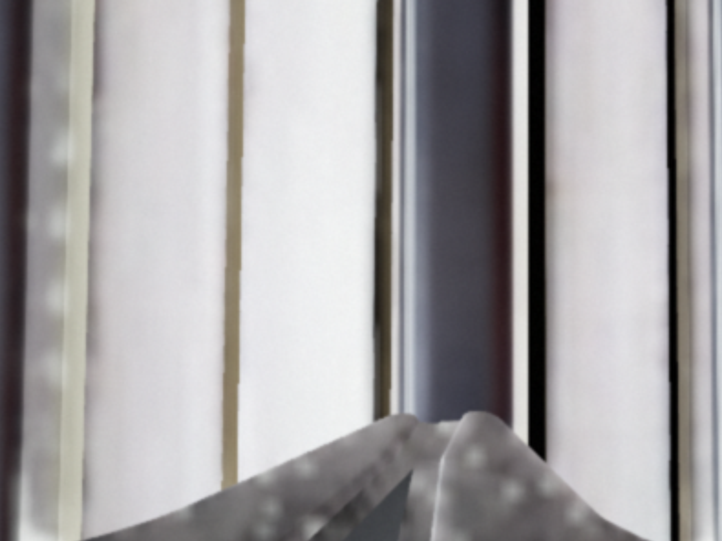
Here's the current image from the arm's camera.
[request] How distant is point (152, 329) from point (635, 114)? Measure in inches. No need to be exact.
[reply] About 2 in, straight-line.
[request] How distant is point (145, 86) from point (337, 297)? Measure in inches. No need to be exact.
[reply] About 1 in, straight-line.
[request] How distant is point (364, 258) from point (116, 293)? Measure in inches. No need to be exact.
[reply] About 1 in, straight-line.
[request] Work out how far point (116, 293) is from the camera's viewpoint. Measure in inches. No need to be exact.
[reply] 8 in, roughly.
